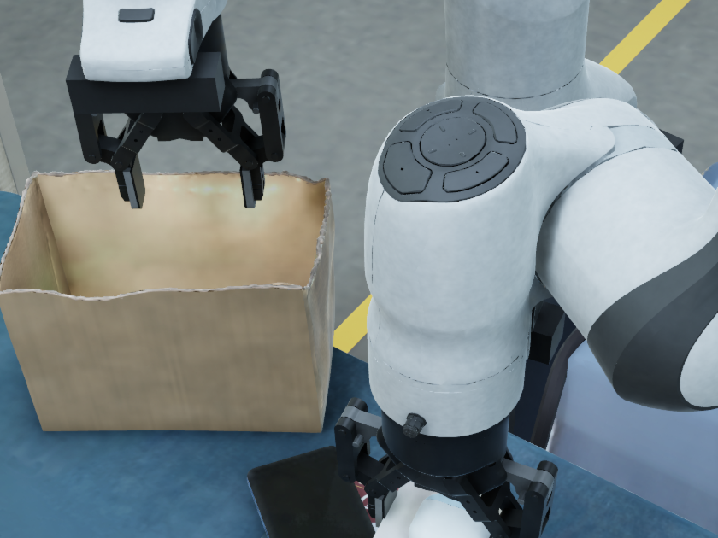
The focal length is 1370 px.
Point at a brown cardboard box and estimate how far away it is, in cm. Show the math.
Location: (105, 303)
Opposite edges: (164, 172), (164, 430)
Size in the image = 430 - 172 = 258 px
True size ≈ 20.0 cm
Depth = focal length * true size / size in the image = 1370 * 20.0 / 258 = 106.2 cm
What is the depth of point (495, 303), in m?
0.68
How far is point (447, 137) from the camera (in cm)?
65.4
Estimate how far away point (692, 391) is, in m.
0.65
